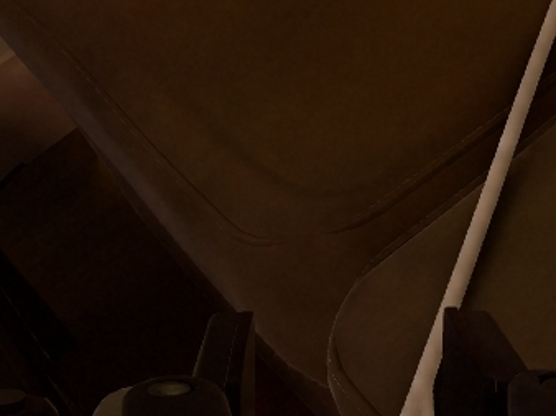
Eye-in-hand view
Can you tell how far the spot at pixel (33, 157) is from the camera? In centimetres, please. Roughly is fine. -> The camera is 135 cm from the spot at pixel (33, 157).
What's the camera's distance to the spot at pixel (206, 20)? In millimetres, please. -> The spot at pixel (206, 20) sits about 521 mm away.
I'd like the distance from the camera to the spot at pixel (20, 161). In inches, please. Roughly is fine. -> The depth is 53 in.
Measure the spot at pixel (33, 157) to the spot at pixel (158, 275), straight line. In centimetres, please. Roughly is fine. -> It's about 36 cm.
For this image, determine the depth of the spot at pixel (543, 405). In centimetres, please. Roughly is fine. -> 10 cm, roughly.
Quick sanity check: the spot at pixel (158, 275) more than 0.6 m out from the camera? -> yes
